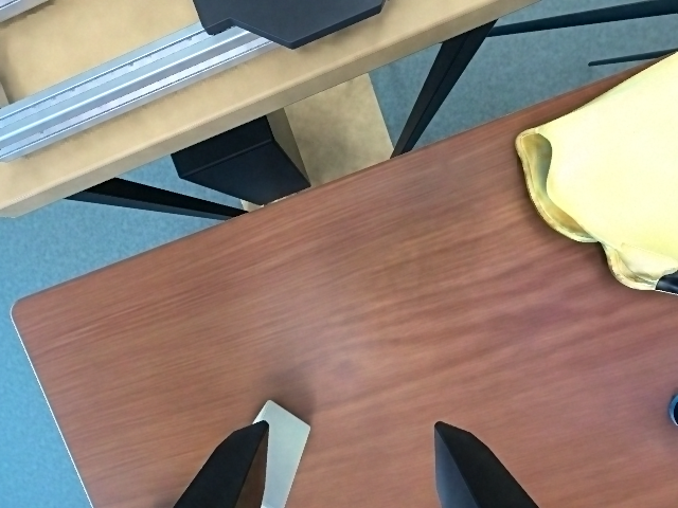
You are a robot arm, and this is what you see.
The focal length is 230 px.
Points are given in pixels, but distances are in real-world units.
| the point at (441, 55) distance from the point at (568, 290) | 282 millimeters |
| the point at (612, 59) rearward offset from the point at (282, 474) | 493 millimeters |
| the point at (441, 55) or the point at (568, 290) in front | The point at (568, 290) |
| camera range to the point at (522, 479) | 161 millimeters |
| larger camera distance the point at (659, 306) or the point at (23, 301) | The point at (23, 301) |
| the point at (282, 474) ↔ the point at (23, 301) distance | 228 millimeters |
